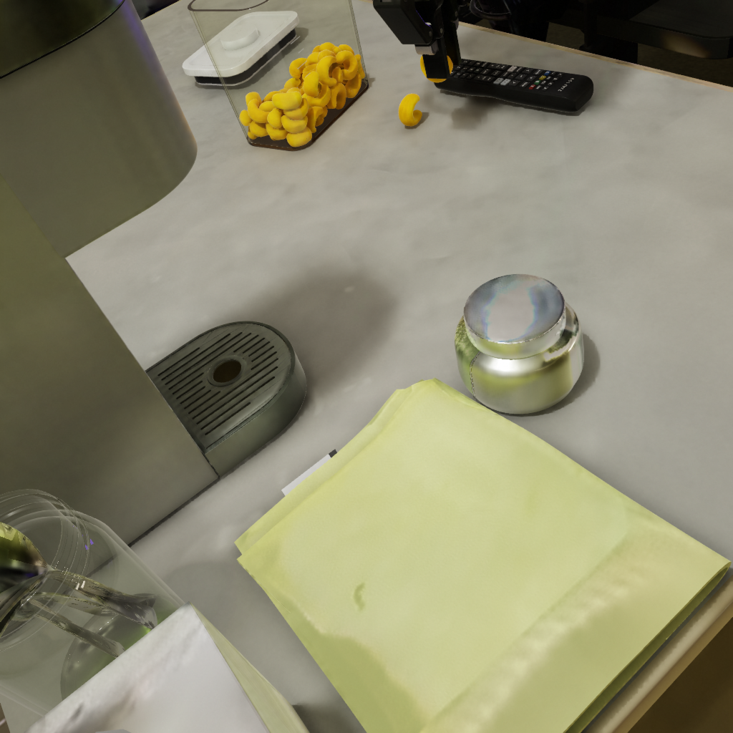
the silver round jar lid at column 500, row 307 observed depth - 43.8 centimeters
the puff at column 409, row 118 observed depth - 71.6 centimeters
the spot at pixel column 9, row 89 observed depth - 29.1 centimeters
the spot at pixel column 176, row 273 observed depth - 65.7 centimeters
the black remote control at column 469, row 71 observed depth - 73.2 centimeters
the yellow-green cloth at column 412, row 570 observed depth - 37.1 centimeters
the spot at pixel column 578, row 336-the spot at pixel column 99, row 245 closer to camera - The spot at pixel column 578, row 336
